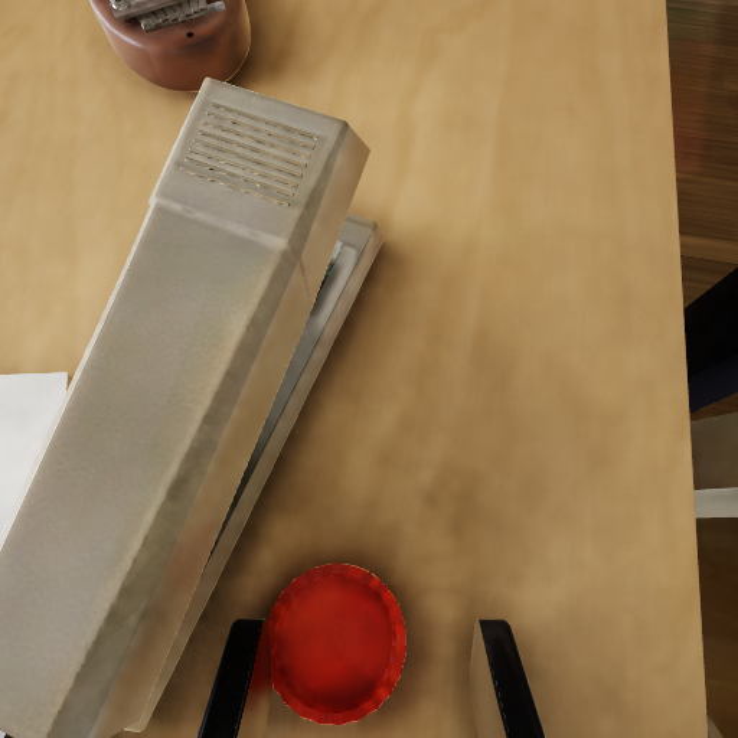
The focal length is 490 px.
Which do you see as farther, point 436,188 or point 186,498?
point 436,188

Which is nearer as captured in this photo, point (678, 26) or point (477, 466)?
point (477, 466)

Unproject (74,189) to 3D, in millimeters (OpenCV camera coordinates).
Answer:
(-98, -60, 161)

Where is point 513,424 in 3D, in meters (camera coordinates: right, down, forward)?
(0.040, 0.015, 0.134)

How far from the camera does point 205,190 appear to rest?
0.297ft

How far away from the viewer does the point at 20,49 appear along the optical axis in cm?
18.5

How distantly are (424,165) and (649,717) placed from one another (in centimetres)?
16.5

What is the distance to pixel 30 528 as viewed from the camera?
0.267ft

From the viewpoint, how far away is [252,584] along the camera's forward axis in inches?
4.68

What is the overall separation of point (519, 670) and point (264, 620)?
0.05 metres

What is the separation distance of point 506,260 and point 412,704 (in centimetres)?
12.3

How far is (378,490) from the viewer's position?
0.13 metres

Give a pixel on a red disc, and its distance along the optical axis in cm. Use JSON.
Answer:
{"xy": [340, 626], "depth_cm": 11.1}

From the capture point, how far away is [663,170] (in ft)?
0.54

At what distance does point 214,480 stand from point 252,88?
0.500ft

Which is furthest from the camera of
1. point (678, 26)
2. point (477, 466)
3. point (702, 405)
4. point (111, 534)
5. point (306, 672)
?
point (678, 26)

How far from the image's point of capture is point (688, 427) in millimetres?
134

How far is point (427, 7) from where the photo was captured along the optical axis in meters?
0.19
